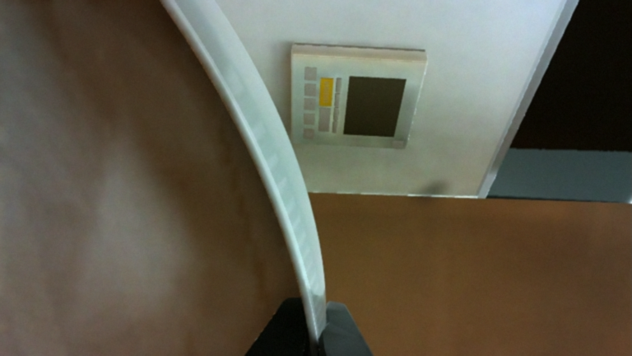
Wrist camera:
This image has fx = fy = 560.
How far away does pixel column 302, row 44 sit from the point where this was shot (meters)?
0.496 m.
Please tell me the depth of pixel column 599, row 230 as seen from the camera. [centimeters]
64.4 cm.
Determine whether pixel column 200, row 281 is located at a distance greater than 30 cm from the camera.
No.
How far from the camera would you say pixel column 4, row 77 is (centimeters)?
11.3 cm.
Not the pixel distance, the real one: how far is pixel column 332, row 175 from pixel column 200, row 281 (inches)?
21.2 in.
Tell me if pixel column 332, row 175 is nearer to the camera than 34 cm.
No.
